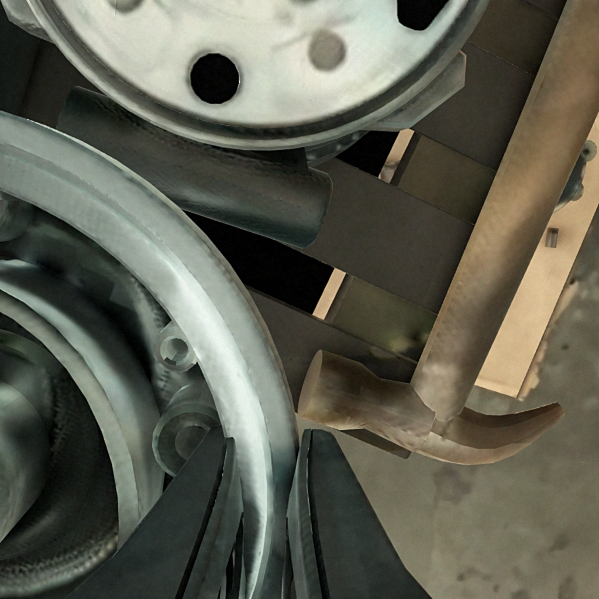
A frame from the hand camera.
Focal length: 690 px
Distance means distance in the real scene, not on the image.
Q1. Distance from the spot at pixel (23, 471) to the spot at pixel (582, 102)?
A1. 21.6 centimeters

Q2. So how far away from us is the spot at pixel (131, 470) in this picture?
A2. 9.4 centimeters

Q3. distance from camera to the spot at pixel (23, 471)?
A3. 10.1 centimeters

Q4. If you stretched a string from the spot at pixel (189, 499) straight to the spot at pixel (76, 405), how long would it be?
A4. 4.5 centimeters

Q5. Tell me the distance from the viewpoint to the spot at pixel (189, 499).
A5. 7.6 centimeters

Q6. Looking at this photo, is the spot at pixel (372, 521) or the spot at pixel (355, 426) farther from where the picture was taken?
A6. The spot at pixel (355, 426)

Q7. I want to know how far the spot at pixel (131, 470) is from the spot at pixel (355, 426).
A7. 17.1 centimeters

Q8. So how far away from us is the spot at pixel (76, 405) in this picture?
A8. 11.3 centimeters

